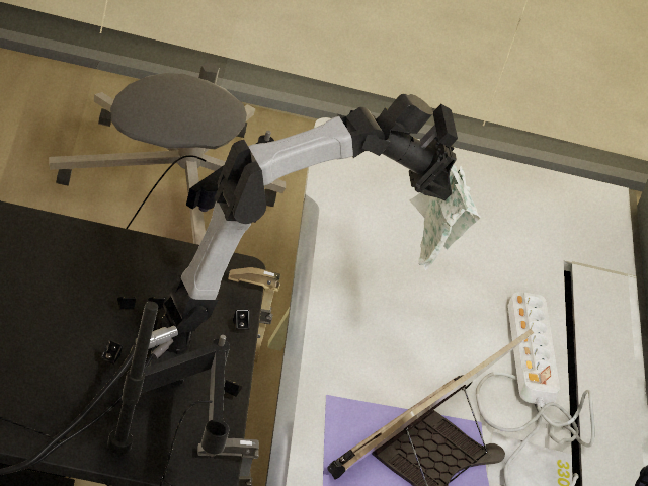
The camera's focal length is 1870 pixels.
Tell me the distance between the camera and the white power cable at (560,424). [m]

I'd estimate 3.72 m.

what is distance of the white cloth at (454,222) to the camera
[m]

About 3.54 m from the camera.

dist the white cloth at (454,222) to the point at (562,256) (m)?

Somewhere around 0.70 m.

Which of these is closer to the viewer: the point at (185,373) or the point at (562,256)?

The point at (185,373) is closest.

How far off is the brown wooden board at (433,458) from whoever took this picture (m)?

I'd estimate 3.59 m.

